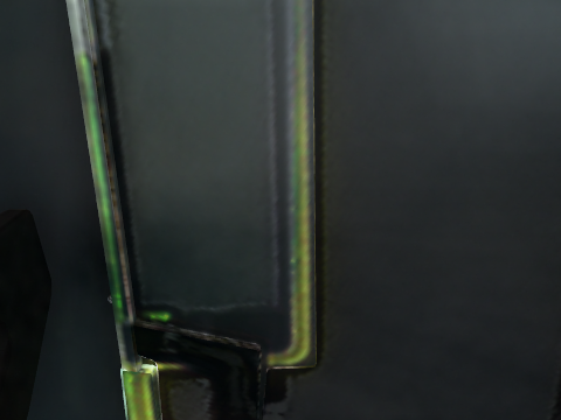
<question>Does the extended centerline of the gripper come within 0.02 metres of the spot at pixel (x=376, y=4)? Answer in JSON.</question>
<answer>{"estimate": false}</answer>
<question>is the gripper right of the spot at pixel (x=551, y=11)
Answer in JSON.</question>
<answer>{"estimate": false}</answer>
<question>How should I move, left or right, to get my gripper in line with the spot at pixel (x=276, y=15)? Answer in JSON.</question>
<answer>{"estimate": "left"}</answer>
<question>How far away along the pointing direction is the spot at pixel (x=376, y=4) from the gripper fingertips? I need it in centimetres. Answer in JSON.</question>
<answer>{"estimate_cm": 0.5}</answer>
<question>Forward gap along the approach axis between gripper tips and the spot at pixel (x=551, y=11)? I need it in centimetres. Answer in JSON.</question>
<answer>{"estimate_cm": 0.5}</answer>
